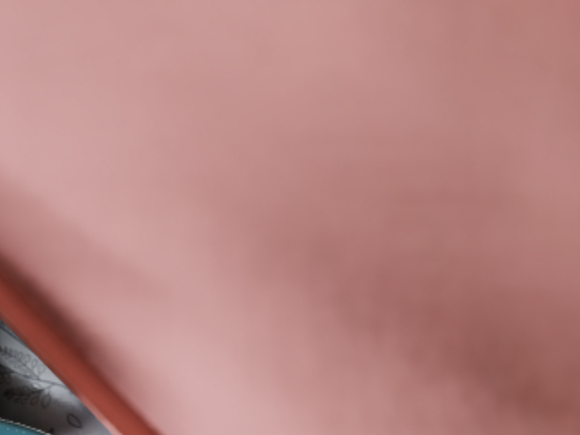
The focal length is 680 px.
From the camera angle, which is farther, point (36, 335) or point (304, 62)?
point (304, 62)

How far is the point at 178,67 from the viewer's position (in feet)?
0.875

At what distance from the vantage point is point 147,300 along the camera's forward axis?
0.249 m

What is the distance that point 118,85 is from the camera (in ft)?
0.865

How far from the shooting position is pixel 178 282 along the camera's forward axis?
25.1cm

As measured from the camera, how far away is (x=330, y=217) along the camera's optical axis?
0.260 m

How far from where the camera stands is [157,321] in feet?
0.812

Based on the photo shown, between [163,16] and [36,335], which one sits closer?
[36,335]

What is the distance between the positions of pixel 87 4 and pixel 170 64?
38 millimetres

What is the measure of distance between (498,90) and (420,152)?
0.135 ft

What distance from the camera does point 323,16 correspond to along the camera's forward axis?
27.6 centimetres

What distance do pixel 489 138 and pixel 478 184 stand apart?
19mm

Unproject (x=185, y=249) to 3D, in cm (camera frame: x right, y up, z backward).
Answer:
(-3.9, -1.2, -25.4)

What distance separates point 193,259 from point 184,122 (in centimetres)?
5.2

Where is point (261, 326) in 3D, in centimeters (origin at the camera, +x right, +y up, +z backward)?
(-1.0, -4.1, -25.0)

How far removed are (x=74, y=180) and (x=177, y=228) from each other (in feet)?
0.135

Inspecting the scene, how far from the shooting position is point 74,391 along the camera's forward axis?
0.228 metres

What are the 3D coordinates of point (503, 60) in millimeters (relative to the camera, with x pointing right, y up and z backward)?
(85, 62, -279)

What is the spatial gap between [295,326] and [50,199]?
10.1 cm

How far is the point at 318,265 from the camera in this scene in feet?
0.842
